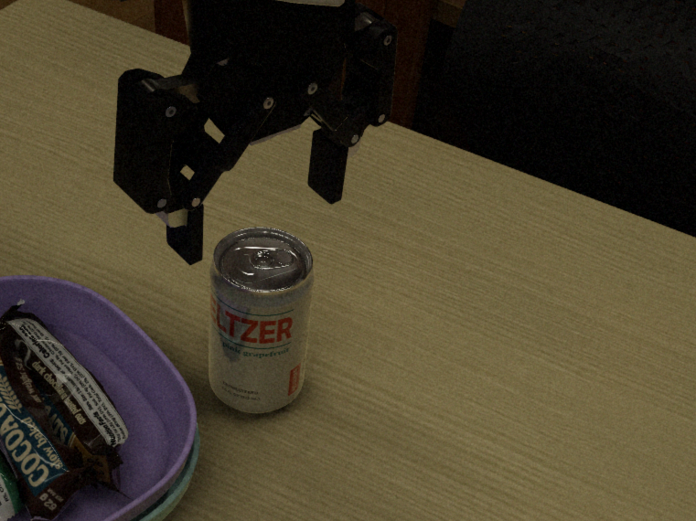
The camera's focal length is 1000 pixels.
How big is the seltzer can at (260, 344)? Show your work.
Physical span: about 11.1 cm
Opposite edges: (260, 413), (262, 226)
Span in the image = sqrt((262 - 260)^2 + (413 - 226)^2) = 187 px
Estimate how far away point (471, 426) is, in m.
0.63
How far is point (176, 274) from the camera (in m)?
0.68
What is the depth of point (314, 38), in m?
0.42
